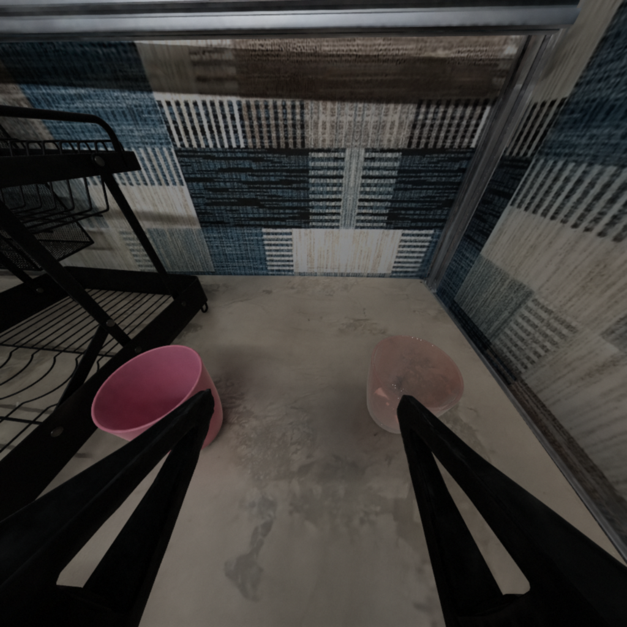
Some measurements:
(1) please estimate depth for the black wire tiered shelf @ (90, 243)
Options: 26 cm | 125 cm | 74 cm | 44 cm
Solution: 44 cm
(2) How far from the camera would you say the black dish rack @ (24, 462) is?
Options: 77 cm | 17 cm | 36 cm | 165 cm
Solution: 17 cm
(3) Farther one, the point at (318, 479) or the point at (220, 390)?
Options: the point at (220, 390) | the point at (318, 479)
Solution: the point at (220, 390)
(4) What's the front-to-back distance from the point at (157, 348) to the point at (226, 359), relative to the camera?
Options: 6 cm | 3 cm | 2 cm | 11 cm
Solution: 11 cm
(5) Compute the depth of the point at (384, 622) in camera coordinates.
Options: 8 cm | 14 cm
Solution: 14 cm
